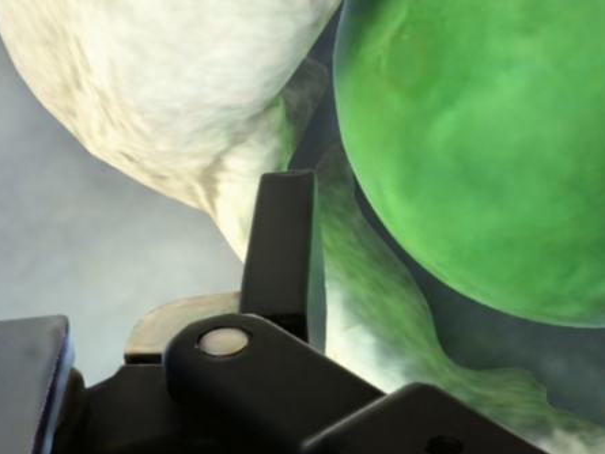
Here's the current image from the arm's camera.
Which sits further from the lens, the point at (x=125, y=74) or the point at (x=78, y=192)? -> point at (x=78, y=192)
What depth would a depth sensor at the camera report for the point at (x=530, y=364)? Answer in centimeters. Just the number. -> 21.8
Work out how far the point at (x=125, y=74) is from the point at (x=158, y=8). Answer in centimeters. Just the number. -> 1.2
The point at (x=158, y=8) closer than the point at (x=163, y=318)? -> No
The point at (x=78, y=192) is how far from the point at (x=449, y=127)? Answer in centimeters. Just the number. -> 9.8
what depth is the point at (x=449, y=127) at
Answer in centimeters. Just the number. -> 16.5
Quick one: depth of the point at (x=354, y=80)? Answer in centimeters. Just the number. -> 18.1
